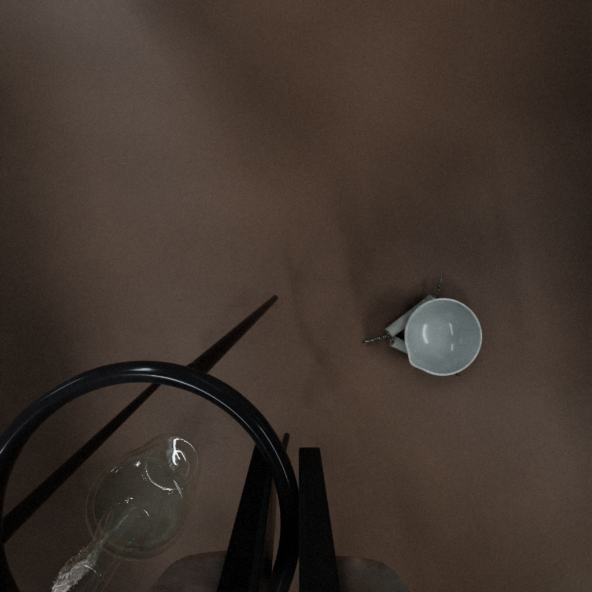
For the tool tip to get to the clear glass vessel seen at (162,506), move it 9.4 centimetres to the left, 9.2 centimetres down and 8.9 centimetres forward.
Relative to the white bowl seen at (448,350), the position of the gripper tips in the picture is lower.
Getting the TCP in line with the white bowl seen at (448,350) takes 14.4 centimetres to the right and 1.1 centimetres up.
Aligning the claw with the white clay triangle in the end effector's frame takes 9.7 centimetres to the right and 1.6 centimetres up.
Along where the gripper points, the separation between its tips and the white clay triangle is 13.4 centimetres.
